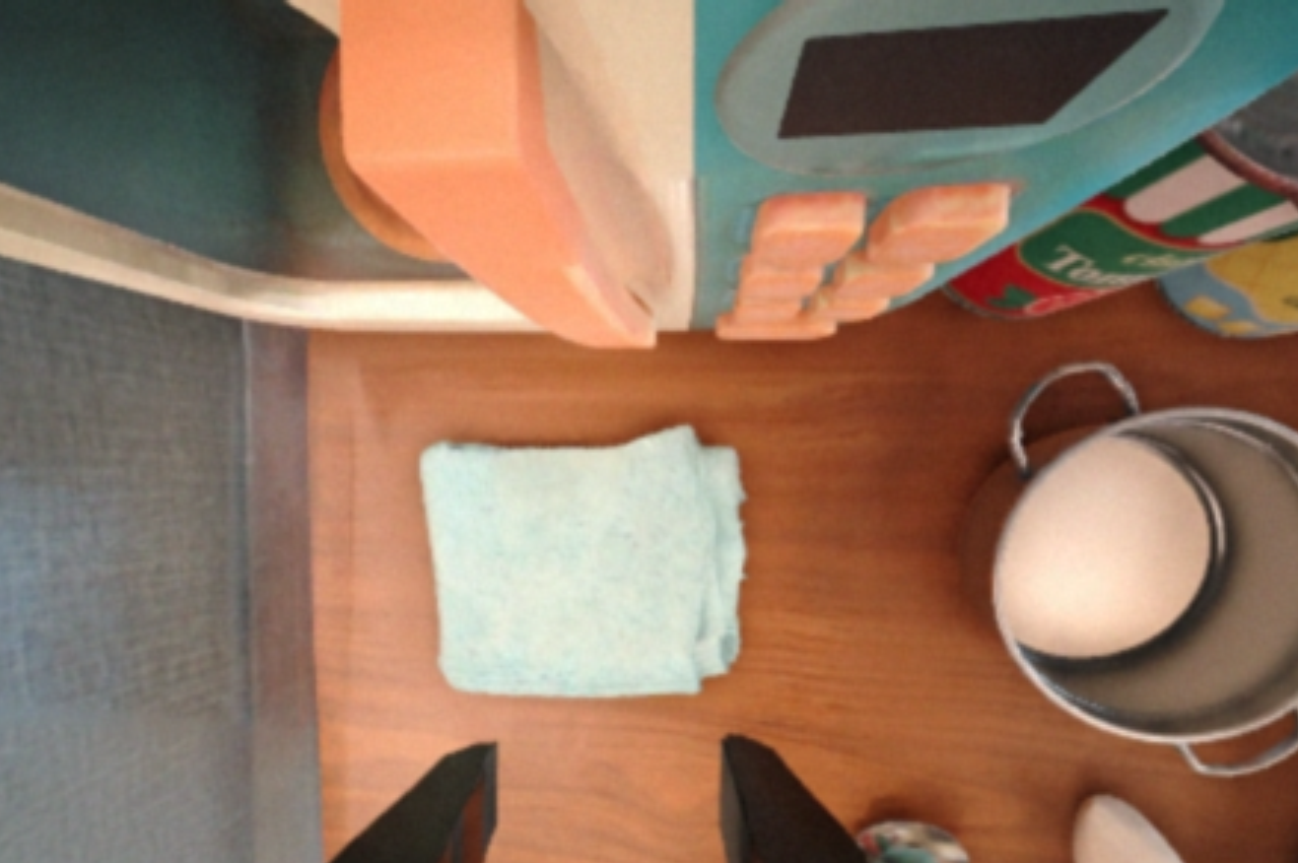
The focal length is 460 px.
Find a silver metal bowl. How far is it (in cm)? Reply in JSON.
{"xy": [1172, 607], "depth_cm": 16.2}
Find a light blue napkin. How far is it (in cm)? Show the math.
Position in the image: (533, 545)
Edge pixels: (434, 575), (744, 556)
Apparent span = √((744 - 434)² + (575 - 556)²) = 311 px
Real span ≈ 12.1 cm
Depth = focal length · real span / apparent span = 460 · 12.1 / 311 = 17.9 cm
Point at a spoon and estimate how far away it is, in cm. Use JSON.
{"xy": [935, 852], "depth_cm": 17.0}
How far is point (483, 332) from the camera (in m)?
0.181
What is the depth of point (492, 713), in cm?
19.4
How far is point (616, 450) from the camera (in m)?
0.170
